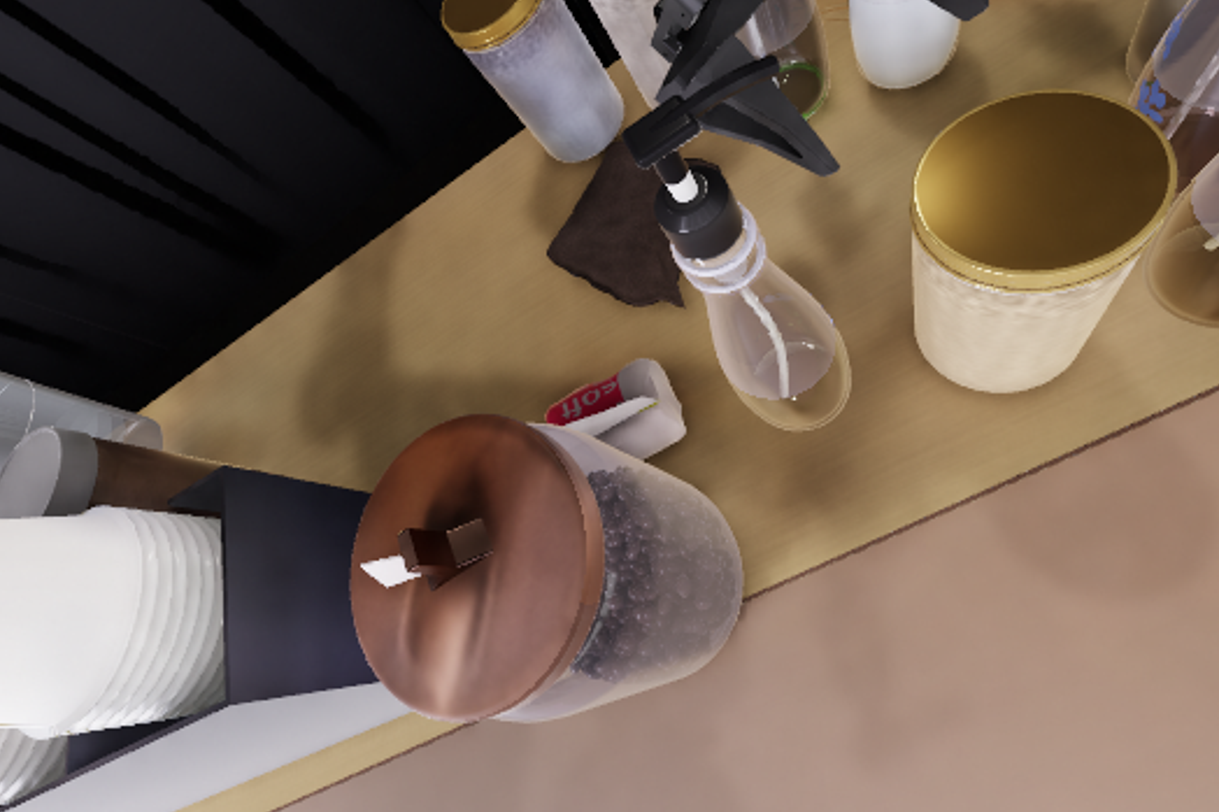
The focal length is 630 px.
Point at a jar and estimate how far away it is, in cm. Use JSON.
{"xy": [959, 326], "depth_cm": 31.6}
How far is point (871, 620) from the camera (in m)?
0.376
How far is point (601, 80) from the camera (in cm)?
55.8
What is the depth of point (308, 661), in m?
0.295
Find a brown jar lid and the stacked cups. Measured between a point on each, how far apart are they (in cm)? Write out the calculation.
Brown jar lid: at (431, 568), depth ≈ 23.7 cm
Stacked cups: at (43, 615), depth ≈ 23.3 cm
Difference in the image plane ≈ 14.4 cm
Depth difference = 23.7 − 23.3 = 0.4 cm
Distance = √(difference in the image plane² + depth difference²) = √(14.4² + 0.4²) = 14.4 cm
